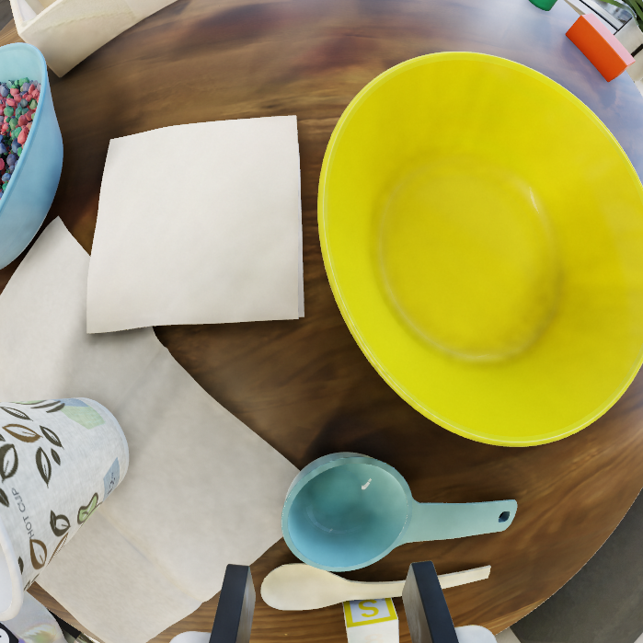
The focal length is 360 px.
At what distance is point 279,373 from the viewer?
0.598 ft

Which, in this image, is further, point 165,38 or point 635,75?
point 635,75

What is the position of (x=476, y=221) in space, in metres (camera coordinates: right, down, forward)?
(0.087, -0.056, 0.185)

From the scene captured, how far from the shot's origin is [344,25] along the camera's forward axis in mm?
194

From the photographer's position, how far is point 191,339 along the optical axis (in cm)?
18.2

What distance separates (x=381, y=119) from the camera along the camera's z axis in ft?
0.454

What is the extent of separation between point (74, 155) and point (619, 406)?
1.354ft

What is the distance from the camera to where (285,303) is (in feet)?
0.591

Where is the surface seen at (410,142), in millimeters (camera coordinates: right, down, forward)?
(46, -91, 164)

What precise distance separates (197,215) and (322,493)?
0.163m

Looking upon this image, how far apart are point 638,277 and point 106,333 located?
0.290 meters

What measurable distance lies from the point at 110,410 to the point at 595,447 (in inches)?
12.24

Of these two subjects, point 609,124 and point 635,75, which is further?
point 635,75

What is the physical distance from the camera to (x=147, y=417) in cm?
17.5

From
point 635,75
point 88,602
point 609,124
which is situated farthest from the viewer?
point 635,75

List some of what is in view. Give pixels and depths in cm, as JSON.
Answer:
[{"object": "white napkin", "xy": [212, 204], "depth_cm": 18.1}, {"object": "blue bowl", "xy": [6, 239], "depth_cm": 13.8}, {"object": "teal scoop", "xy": [352, 491], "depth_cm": 17.8}, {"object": "yellow bowl", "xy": [530, 249], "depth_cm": 18.5}, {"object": "toy block", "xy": [375, 636], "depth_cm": 14.8}, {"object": "cream spoon", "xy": [314, 594], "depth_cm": 17.2}]

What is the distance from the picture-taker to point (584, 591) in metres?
0.654

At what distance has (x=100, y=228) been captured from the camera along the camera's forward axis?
0.581ft
